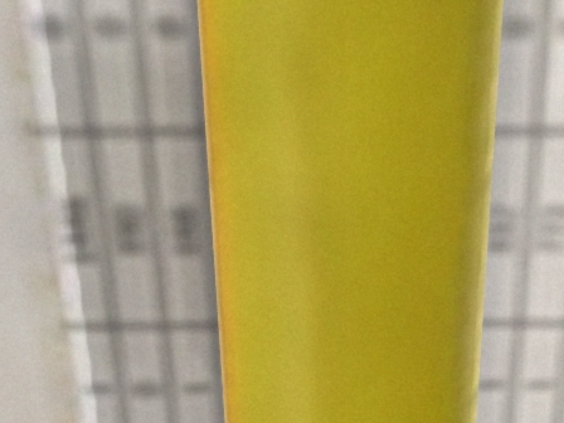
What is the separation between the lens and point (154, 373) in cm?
9.9

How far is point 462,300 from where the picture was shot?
0.257 ft

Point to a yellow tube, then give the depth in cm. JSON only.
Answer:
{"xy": [324, 120], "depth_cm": 7.0}

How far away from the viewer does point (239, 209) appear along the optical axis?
75 mm

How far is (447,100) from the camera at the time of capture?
70 millimetres

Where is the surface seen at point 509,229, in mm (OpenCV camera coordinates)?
(16, 1, 92)

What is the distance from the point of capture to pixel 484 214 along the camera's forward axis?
7.7cm

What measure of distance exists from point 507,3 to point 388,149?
0.018m

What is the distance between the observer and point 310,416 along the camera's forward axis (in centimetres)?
8.1

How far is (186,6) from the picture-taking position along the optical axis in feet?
0.276

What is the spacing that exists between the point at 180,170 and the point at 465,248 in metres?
0.023

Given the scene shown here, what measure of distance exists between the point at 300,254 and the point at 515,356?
0.030 metres

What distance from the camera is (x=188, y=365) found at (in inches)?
3.89

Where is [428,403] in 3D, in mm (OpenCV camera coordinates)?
(9, 12, 81)
